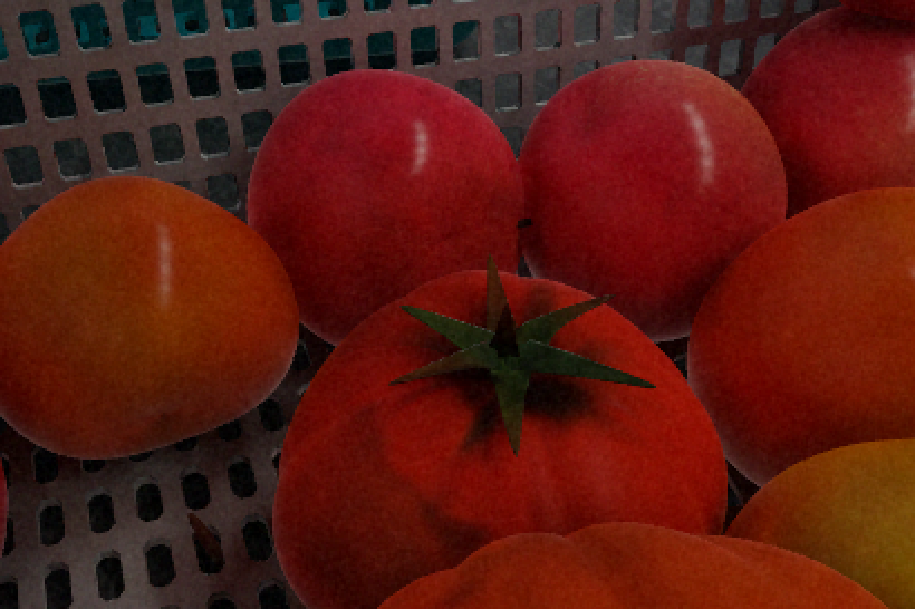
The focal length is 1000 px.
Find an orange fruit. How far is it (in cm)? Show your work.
Location: (213, 306)
Edges: (80, 185), (174, 443)
Apparent size = √((174 - 80)² + (443 - 185)²) = 275 px
Physical size ≈ 5.2 cm
Distance = focal length × physical size / apparent size = 1000 × 5.2 / 275 = 18.9 cm
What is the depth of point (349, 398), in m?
0.16
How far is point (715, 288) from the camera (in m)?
0.19
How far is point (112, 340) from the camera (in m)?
0.17
